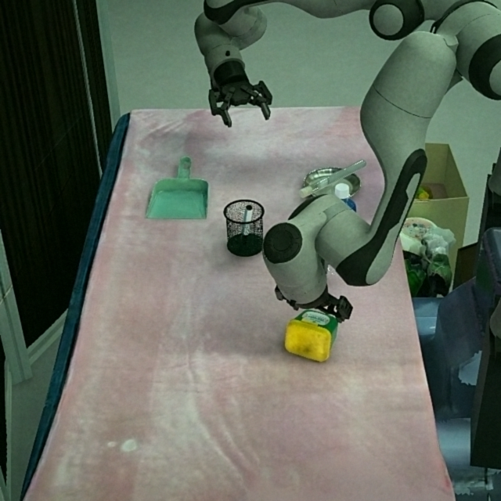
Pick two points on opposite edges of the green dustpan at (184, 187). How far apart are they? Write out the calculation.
Physical span ≈ 13.2 cm
Edge pixels: (153, 187), (208, 188)
Span in the image = √((208 − 153)² + (188 − 187)²) = 55 px
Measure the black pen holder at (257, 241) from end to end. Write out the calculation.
Physical span ≈ 12.6 cm
Edge pixels: (243, 199), (243, 256)
Span in the image = 256 − 199 = 57 px
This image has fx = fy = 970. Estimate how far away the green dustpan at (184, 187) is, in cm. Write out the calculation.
Distance = focal length × physical span / span in the image = 970 × 13.2 / 55 = 232.8 cm
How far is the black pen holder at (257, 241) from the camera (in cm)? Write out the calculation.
Distance = focal length × physical span / span in the image = 970 × 12.6 / 57 = 214.4 cm
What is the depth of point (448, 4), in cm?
208.2
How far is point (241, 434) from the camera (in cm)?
173.8
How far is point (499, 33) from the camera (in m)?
1.449
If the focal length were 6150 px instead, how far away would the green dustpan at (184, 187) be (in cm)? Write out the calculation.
Distance = focal length × physical span / span in the image = 6150 × 13.2 / 55 = 1476.0 cm
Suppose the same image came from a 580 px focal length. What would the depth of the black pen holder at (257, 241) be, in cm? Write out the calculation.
Distance = focal length × physical span / span in the image = 580 × 12.6 / 57 = 128.2 cm
